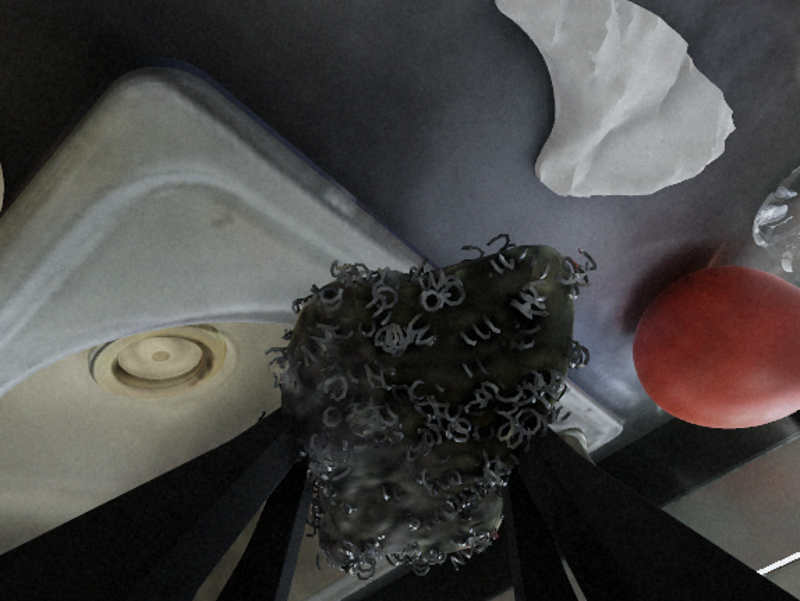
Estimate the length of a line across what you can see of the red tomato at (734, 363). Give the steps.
Actual span ≈ 7.2 cm
Opposite edges: (734, 265), (734, 427)
Span in pixels = 427 − 265 = 162 px
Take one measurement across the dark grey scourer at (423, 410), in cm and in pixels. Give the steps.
Actual span ≈ 5.2 cm
Opposite edges: (295, 430), (566, 388)
Span in pixels = √((566 − 295)² + (430 − 388)²) = 274 px
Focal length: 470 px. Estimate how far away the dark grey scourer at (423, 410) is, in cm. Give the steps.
Depth = focal length × actual span / span in pixels = 470 × 5.2 / 274 = 8.9 cm
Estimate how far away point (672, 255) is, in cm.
21.6
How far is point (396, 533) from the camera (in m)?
0.11
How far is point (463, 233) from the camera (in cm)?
16.1
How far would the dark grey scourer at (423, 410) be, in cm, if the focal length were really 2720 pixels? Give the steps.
Depth = focal length × actual span / span in pixels = 2720 × 5.2 / 274 = 51.6 cm
